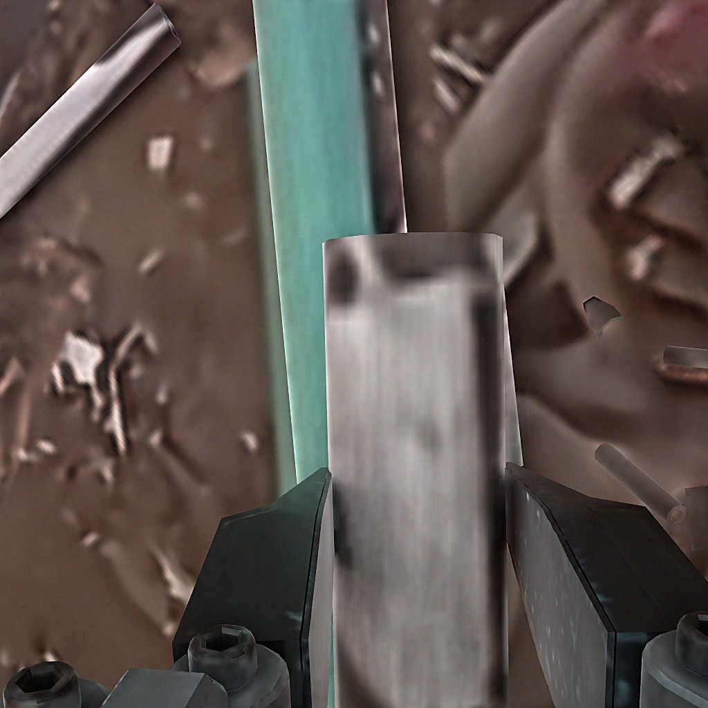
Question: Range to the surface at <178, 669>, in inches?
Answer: ~2.6 in

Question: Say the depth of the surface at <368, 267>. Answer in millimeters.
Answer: ~110 mm

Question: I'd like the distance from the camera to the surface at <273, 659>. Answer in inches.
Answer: ~2.6 in

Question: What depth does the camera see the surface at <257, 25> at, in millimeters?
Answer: ~187 mm

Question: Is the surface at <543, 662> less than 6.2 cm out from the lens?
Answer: no

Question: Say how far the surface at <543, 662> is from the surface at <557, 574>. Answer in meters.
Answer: ~0.016 m

